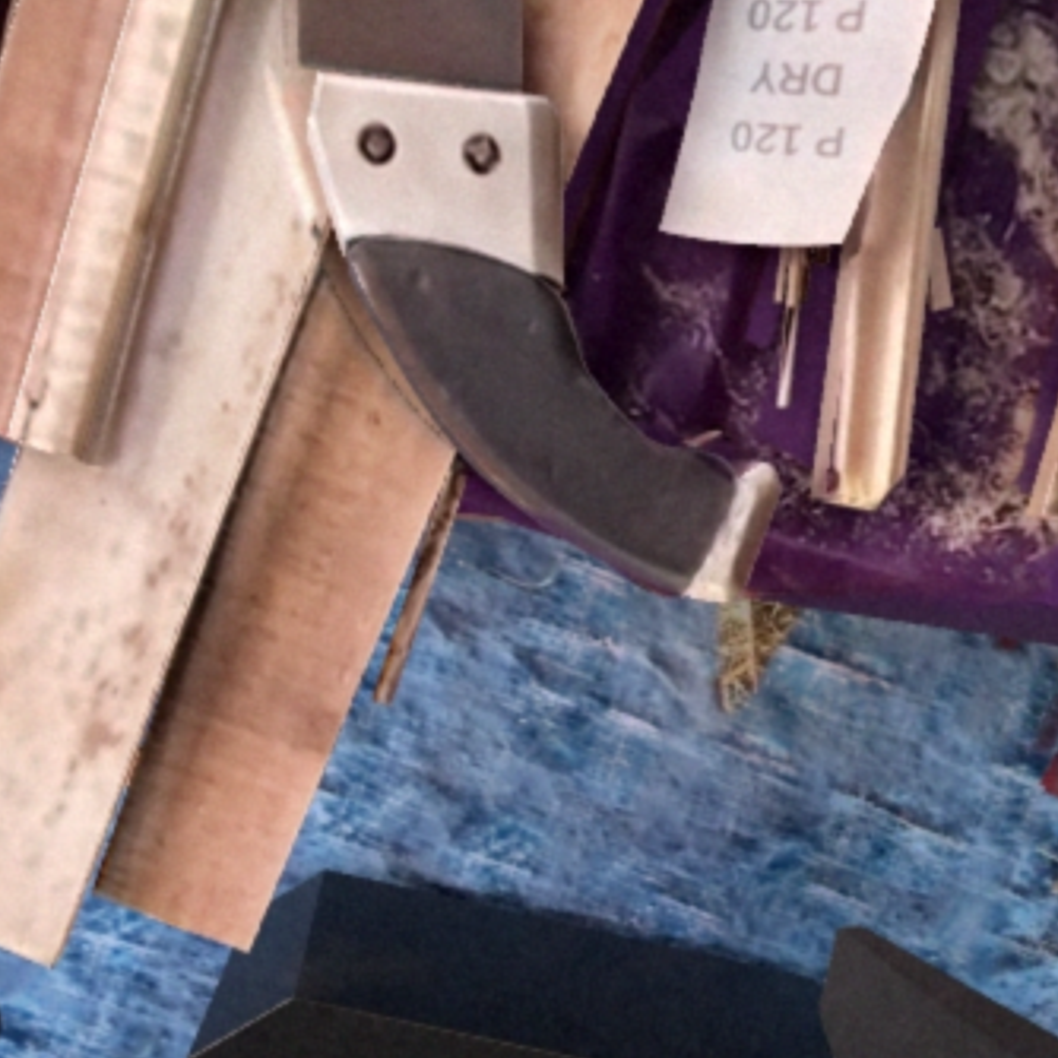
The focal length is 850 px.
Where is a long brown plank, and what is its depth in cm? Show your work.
Pixel: (337, 495)
Endpoints: (209, 561), (414, 637)
Span in pixels = √((414 − 209)² + (637 − 561)²) = 219 px
True span ≈ 6.3 cm
Depth = focal length × true span ÷ span in pixels = 850 × 6.3 ÷ 219 = 24.5 cm
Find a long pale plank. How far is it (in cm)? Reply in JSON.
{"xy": [4, 825], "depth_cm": 24.0}
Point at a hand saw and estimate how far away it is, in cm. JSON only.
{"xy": [492, 353], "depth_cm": 22.6}
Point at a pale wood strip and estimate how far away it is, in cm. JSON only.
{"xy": [869, 372], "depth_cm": 25.1}
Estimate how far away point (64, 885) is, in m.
0.242
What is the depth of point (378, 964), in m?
0.651
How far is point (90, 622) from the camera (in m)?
0.235
